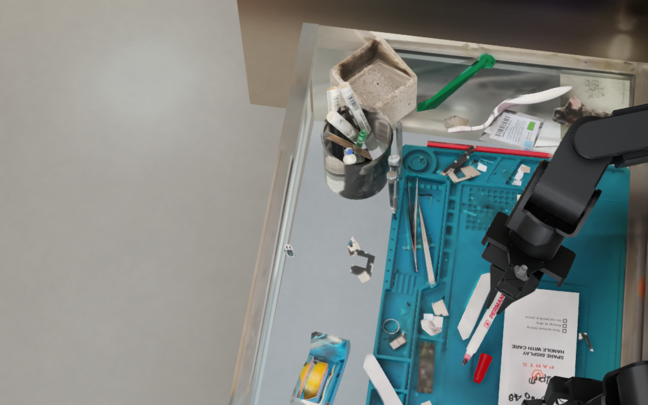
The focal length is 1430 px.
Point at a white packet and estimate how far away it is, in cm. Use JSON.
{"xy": [528, 131], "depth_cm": 192.6}
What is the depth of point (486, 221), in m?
1.86
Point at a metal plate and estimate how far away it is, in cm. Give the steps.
Location: (463, 171)
Edges: (450, 177), (475, 169)
Size in pixels = sqrt((475 - 450)**2 + (177 - 169)**2) = 26 px
True size ~ 3.5 cm
Depth = focal length * true size / size in pixels = 1430 * 3.5 / 26 = 192.5 cm
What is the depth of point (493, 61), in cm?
198.2
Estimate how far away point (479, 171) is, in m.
1.90
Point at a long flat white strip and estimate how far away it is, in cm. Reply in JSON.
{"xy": [378, 379], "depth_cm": 174.7}
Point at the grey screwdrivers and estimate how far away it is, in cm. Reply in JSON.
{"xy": [392, 181], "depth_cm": 176.8}
